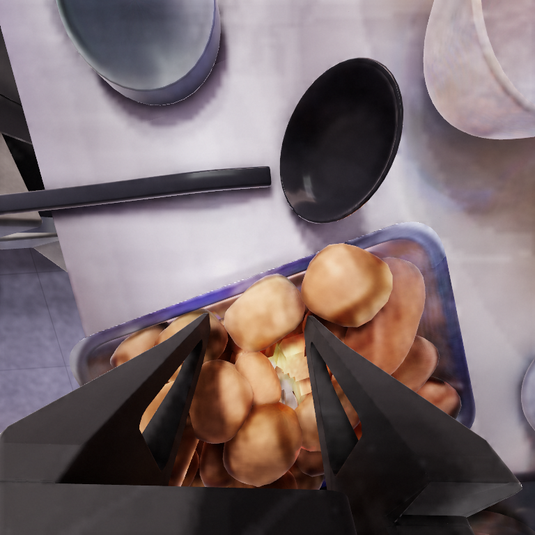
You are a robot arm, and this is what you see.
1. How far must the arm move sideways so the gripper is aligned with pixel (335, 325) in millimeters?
right by 51 mm
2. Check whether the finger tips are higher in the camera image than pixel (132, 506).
yes
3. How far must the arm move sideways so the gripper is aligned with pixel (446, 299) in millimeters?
right by 123 mm
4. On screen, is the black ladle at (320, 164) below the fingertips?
no
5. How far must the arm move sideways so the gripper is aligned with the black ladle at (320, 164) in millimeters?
right by 43 mm
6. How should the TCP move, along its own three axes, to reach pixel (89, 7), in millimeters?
left by 96 mm, then up by 165 mm, then forward by 79 mm
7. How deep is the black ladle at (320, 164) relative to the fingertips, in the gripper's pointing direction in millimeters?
approx. 62 mm
